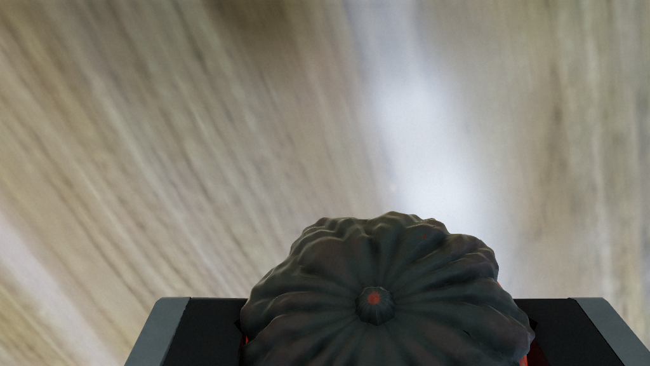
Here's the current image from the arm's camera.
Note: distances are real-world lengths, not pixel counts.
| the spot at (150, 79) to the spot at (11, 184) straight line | 6 cm. |
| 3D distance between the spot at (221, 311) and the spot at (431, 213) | 11 cm. |
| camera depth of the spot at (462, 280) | 7 cm. |
